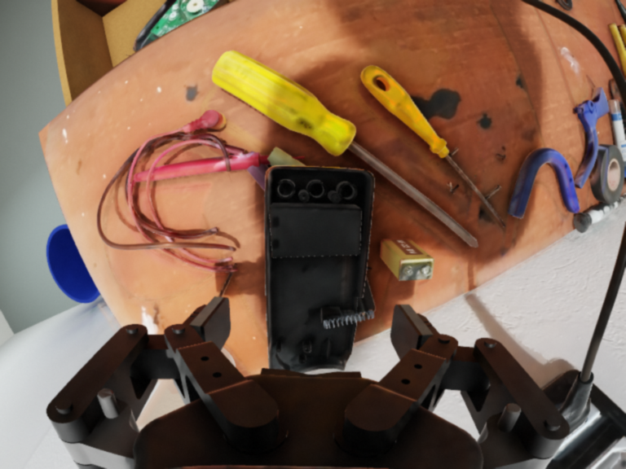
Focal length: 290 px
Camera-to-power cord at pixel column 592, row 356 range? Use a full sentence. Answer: The depth of the power cord at pixel column 592, row 356 is 74 mm.
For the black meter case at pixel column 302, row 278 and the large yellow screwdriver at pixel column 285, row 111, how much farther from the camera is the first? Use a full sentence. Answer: The extra depth of the black meter case at pixel column 302, row 278 over the large yellow screwdriver at pixel column 285, row 111 is 43 mm.
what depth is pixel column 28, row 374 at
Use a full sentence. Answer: In camera coordinates, pixel column 28, row 374 has a depth of 416 mm.
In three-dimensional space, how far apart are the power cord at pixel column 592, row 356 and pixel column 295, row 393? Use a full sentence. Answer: Taking depth into account, the power cord at pixel column 592, row 356 and pixel column 295, row 393 are 124 mm apart.
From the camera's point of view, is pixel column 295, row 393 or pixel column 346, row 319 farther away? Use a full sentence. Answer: Checking pixel column 346, row 319 against pixel column 295, row 393, the farther from the camera turns out to be pixel column 346, row 319.
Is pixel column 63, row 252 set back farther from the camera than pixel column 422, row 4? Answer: yes
